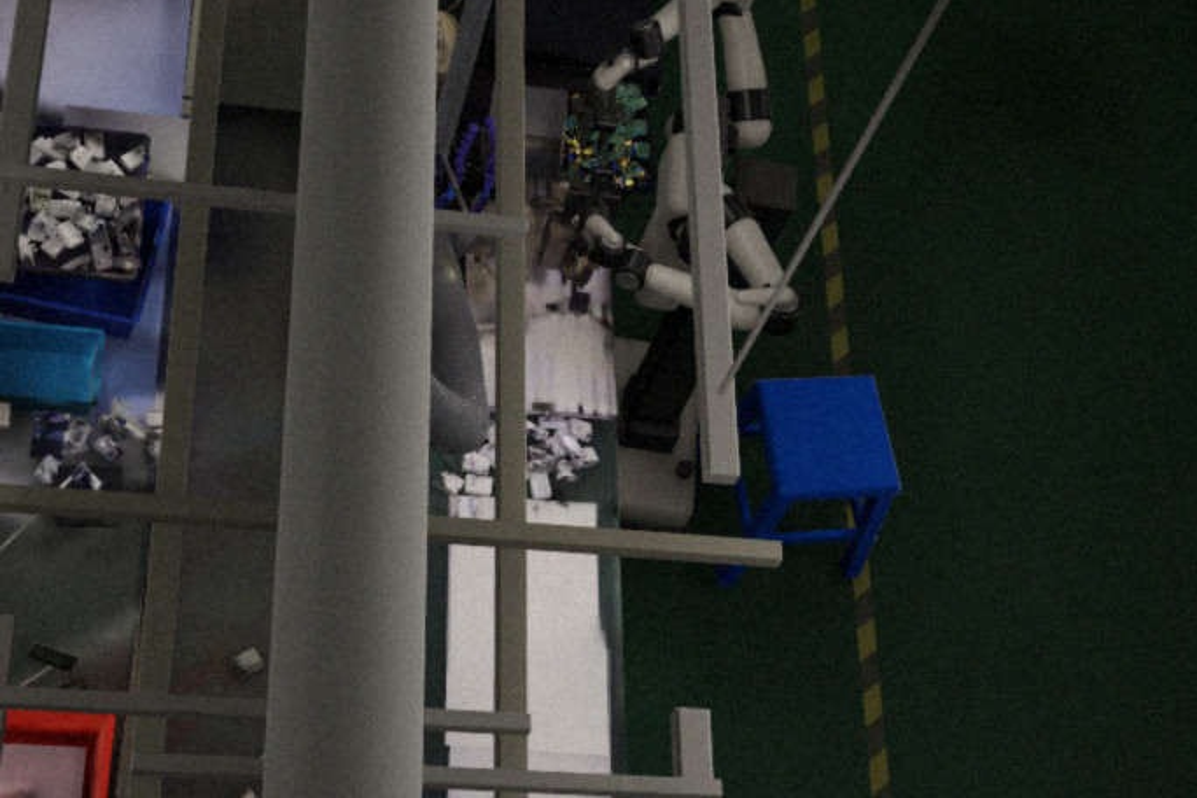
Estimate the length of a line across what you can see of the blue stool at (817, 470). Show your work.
Physical span ≈ 39.9 cm
Opposite edges: (817, 378), (817, 542)
Apparent span = 542 − 378 = 164 px
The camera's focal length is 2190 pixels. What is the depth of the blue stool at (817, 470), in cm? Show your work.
Distance = focal length × physical span / apparent span = 2190 × 39.9 / 164 = 532.8 cm
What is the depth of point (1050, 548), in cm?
556.4
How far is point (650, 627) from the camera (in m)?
5.167
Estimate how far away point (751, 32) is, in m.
4.367
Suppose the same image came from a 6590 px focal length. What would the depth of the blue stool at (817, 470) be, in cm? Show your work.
Distance = focal length × physical span / apparent span = 6590 × 39.9 / 164 = 1603.3 cm
